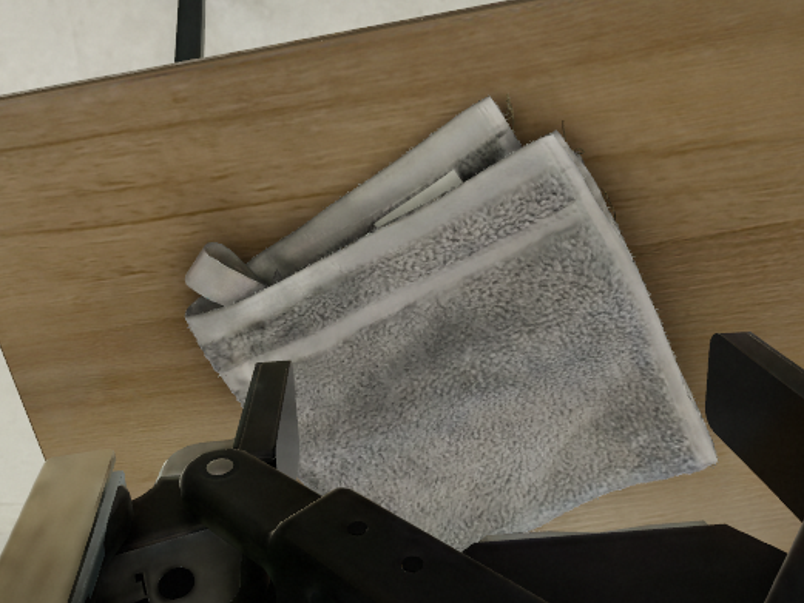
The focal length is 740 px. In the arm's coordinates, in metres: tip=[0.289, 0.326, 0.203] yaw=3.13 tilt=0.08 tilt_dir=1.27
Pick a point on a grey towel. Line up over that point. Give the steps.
Grey towel: at (525, 377)
Going straight down, the gripper lands at: (428, 186)
Error right in the image ≈ 0.039 m
Error up in the image ≈ -0.081 m
Image right, in the arm's axes = (cos(yaw), sin(yaw)) = (cos(3.13), sin(3.13)) = (-1.000, 0.012)
Image up, in the arm's axes = (-sin(yaw), cos(yaw)) = (-0.012, -1.000)
Move = error right × image right + error up × image up = 0.039 × (-1.000, 0.012) + (-0.081) × (-0.012, -1.000) = (-0.038, 0.081) m
Target = tip + move = (0.289, 0.326) + (-0.038, 0.081) = (0.251, 0.407) m
Distance to move = √((-0.038)² + 0.081²) = 0.089 m
Lined up to begin with (within 0.02 m)? 0.089 ≥ 0.02, so no
